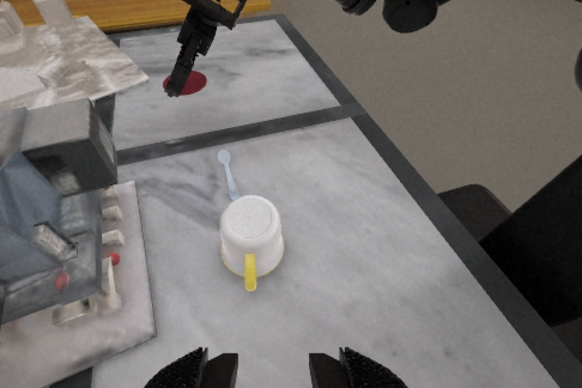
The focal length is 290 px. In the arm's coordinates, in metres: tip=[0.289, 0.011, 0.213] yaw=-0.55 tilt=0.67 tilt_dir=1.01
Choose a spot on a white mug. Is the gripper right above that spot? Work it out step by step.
White mug: pixel (259, 252)
Where the gripper would land: (272, 386)
Offset right in the picture ≈ -0.017 m
Offset up in the picture ≈ 0.139 m
Picture right, in the arm's axes = (cos(yaw), sin(yaw)) = (cos(-0.55), sin(-0.55)) = (0.853, -0.523)
Picture up, in the arm's axes = (-sin(yaw), cos(yaw)) = (0.523, 0.853)
Move = offset right * picture right + offset up * picture up = -0.017 * (0.853, -0.523) + 0.139 * (0.523, 0.853) = (0.058, 0.127) m
Target = tip + move = (0.289, 0.011) + (0.058, 0.127) = (0.347, 0.138) m
Distance to move = sqrt(0.058^2 + 0.127^2) = 0.140 m
Lined up (within 0.02 m)? 0.140 >= 0.02, so no
